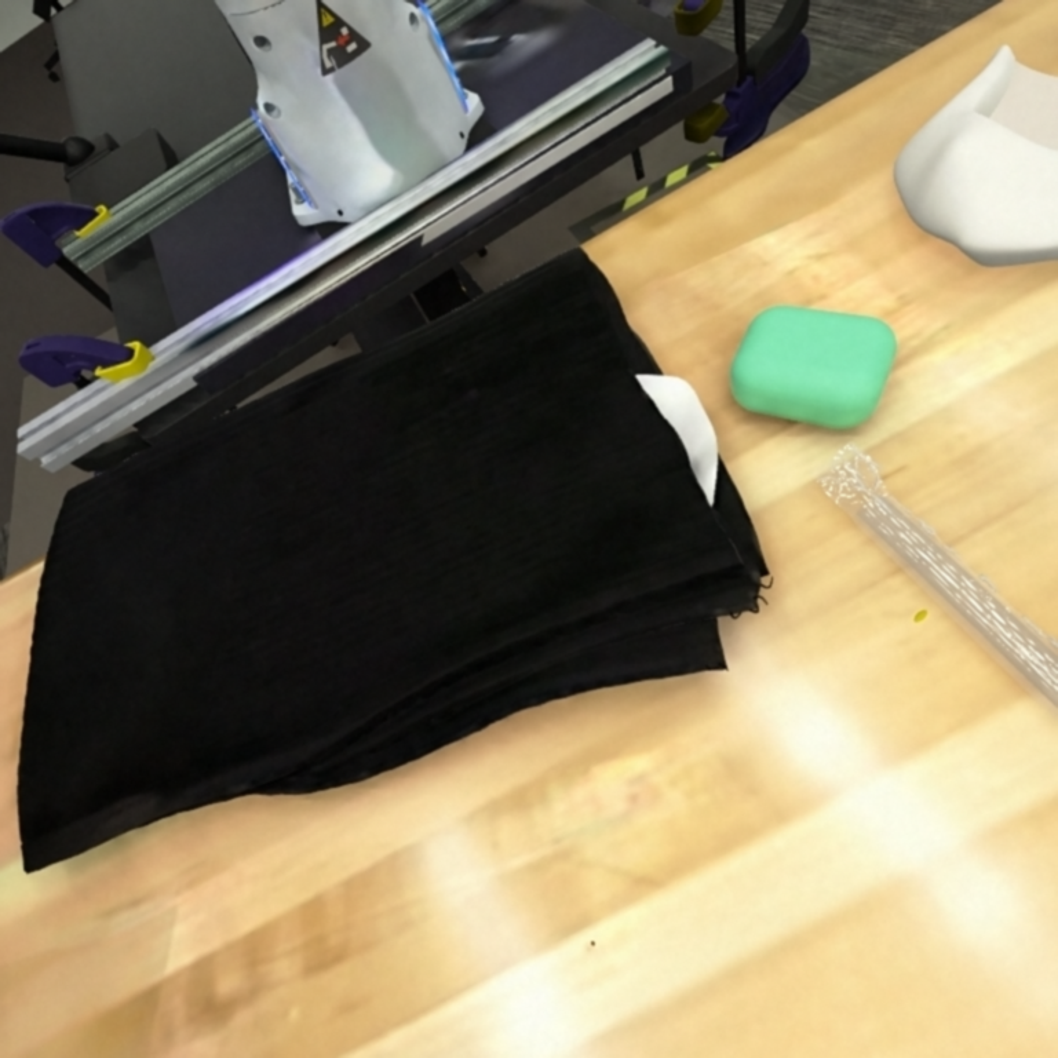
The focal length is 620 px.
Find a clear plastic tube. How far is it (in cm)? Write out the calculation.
Pixel: (1009, 626)
Endpoints: (931, 597), (965, 563)
Span in pixels = √((965 − 931)² + (597 − 563)²) = 48 px
Physical span ≈ 1.7 cm
Depth = focal length × physical span ÷ span in pixels = 620 × 1.7 ÷ 48 = 22.0 cm
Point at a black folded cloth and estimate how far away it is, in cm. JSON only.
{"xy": [270, 601], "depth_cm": 29.0}
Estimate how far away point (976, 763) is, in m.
0.203
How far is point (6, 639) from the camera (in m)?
0.366
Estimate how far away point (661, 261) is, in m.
0.347
